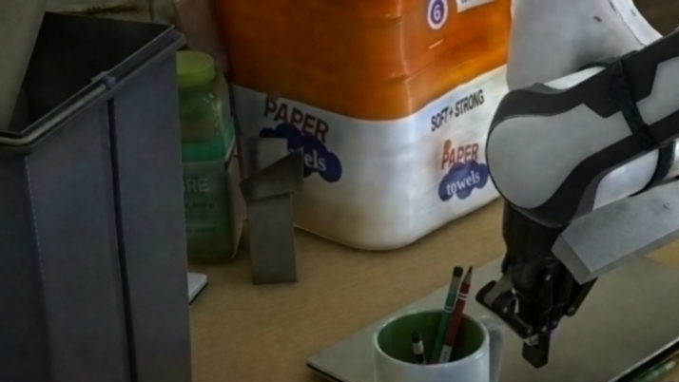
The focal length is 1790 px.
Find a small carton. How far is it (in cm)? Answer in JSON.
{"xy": [272, 243], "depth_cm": 170.7}
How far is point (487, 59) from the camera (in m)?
1.806
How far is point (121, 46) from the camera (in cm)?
133.9
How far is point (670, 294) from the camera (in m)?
1.657
